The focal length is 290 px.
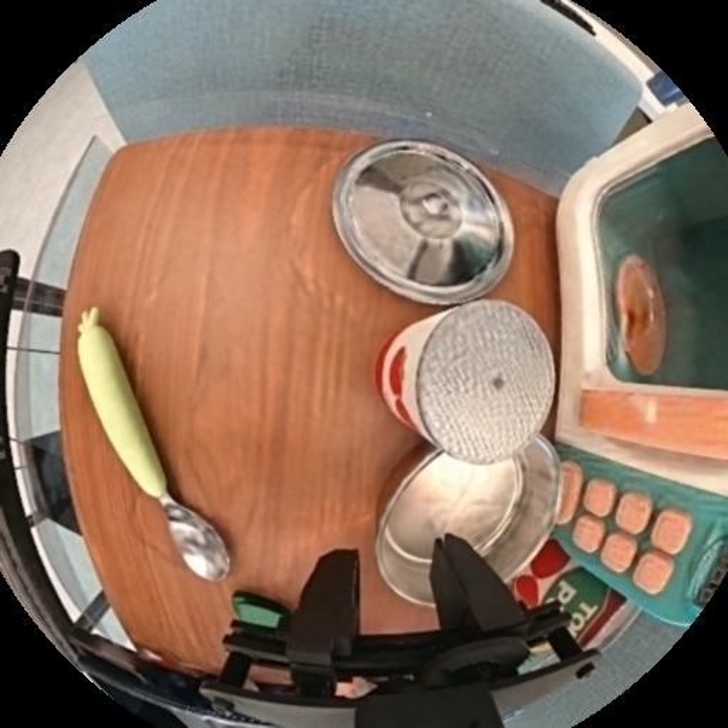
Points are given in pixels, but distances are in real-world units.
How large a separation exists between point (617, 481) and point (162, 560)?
24.3 centimetres

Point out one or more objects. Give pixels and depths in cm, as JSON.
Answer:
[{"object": "food container", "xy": [464, 374], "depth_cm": 6.8}, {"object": "spoon", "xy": [127, 441], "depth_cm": 9.5}]

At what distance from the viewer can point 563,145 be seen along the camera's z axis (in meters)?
0.186

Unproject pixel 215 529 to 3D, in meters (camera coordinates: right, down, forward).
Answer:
(-0.075, 0.084, 0.116)

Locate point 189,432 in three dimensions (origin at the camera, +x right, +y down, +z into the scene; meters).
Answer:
(-0.081, 0.032, 0.115)

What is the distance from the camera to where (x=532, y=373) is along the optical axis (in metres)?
0.072

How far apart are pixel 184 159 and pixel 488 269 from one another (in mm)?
177

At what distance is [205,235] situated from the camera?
0.374 feet

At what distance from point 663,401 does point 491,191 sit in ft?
0.444

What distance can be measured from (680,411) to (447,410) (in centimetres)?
9.0

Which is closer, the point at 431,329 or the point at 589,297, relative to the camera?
the point at 431,329

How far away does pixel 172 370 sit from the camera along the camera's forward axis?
0.371 feet

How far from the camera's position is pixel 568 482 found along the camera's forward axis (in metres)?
0.118

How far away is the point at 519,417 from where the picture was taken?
7.1 cm

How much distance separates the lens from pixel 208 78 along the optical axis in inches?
5.44

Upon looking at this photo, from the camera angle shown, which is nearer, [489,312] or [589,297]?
[489,312]

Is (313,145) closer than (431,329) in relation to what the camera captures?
No

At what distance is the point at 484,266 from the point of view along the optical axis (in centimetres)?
13.4
